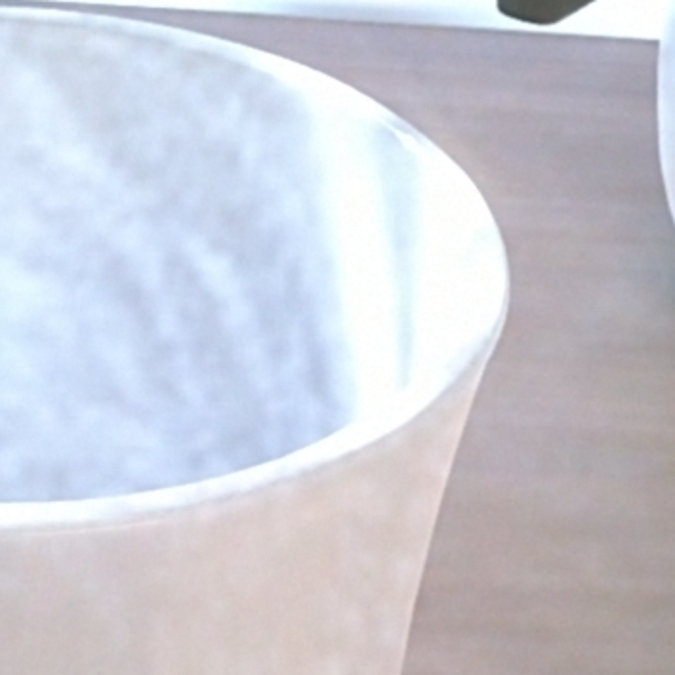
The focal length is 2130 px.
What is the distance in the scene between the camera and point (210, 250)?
20.2cm

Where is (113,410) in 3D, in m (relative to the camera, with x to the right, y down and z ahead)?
(-0.023, 0.007, 0.214)

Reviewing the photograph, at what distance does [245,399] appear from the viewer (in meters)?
0.206

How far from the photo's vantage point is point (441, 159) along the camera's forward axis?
0.181 m

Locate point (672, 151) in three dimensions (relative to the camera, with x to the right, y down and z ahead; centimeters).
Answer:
(5.1, -2.8, 32.6)

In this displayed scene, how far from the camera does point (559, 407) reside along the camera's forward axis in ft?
1.020

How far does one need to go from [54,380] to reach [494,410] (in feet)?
0.354

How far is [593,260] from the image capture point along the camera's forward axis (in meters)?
0.349

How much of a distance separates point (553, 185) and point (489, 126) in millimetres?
23

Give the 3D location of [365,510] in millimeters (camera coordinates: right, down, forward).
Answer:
(2, 12, 149)

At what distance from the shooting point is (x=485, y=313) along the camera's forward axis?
160 millimetres

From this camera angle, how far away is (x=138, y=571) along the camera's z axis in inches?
5.45

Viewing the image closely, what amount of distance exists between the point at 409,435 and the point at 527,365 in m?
0.174

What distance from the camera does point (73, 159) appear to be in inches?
7.97

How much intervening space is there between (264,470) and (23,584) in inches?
0.68

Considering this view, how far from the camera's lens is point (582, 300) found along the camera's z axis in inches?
13.29
